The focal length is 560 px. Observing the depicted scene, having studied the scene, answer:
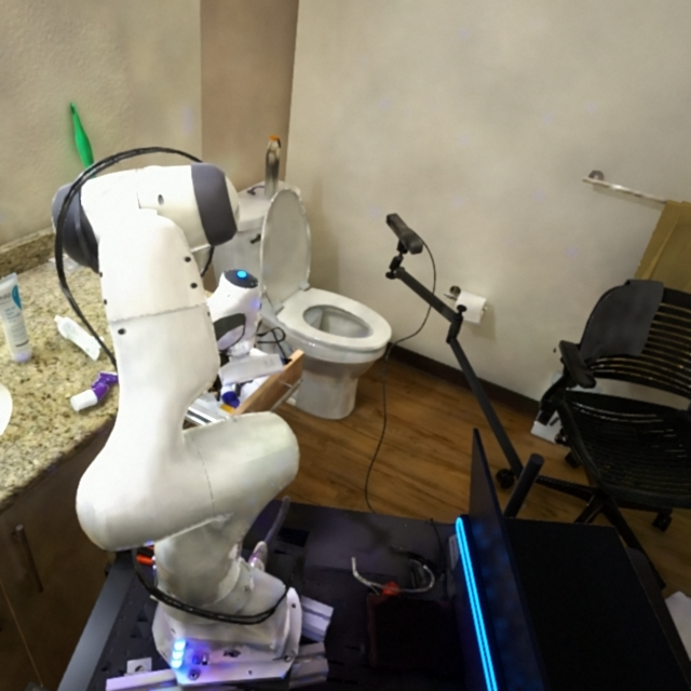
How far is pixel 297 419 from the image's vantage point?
234.0cm

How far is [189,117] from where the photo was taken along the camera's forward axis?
71.46 inches

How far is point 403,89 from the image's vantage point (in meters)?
2.109

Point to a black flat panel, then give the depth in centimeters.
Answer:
[530,593], 87.5 centimeters

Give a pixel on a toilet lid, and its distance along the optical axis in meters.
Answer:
[284, 220], 2.141 meters

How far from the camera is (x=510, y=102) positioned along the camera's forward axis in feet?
6.461

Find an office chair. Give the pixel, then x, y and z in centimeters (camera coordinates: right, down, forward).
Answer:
(612, 314), at (84.2, -9.7, 176.3)

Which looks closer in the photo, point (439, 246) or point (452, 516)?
point (452, 516)

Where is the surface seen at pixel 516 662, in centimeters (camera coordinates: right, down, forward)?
(20.9, 38.7, 68.3)

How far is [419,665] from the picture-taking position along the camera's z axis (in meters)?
0.878

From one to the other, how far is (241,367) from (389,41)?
1.520 meters

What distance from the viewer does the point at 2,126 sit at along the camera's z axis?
1.273 m

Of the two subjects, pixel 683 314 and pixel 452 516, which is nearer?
pixel 683 314

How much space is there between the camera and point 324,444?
2248 millimetres

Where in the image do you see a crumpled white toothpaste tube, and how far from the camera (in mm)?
(63, 326), 1251 mm

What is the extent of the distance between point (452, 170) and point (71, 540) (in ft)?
5.848

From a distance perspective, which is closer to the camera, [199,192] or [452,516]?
[199,192]

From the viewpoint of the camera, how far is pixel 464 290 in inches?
94.60

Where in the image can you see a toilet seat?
(293, 311)

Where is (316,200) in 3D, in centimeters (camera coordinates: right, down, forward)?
(-12.8, -65.2, 251.0)

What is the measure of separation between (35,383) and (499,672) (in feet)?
3.228

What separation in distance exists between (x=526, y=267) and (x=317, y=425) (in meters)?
1.061
